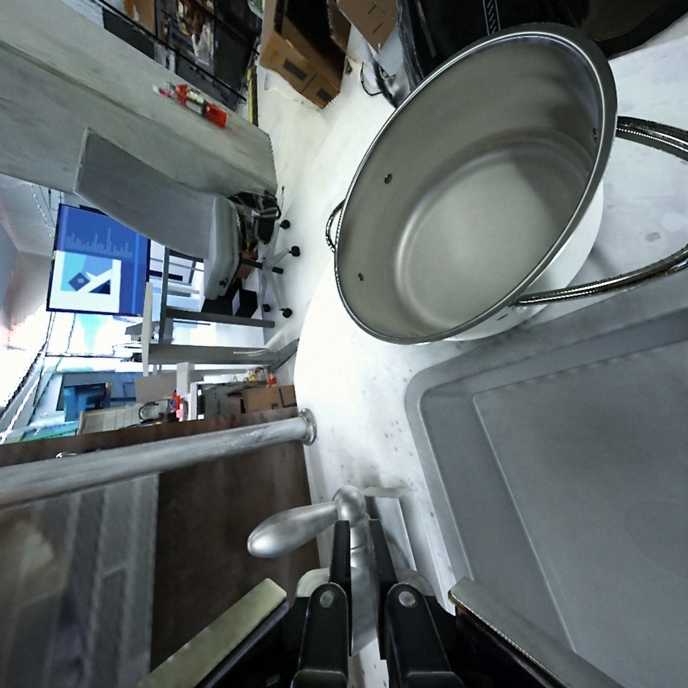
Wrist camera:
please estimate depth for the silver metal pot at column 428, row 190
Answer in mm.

Close to 169 mm.

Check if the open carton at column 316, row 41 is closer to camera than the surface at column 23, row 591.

no

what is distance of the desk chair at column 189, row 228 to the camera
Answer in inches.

About 54.0 in.

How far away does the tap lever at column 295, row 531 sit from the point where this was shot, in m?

0.142 m, roughly.

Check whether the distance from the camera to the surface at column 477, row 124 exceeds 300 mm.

no

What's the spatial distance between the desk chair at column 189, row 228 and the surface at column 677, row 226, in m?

Approximately 1.773 m.

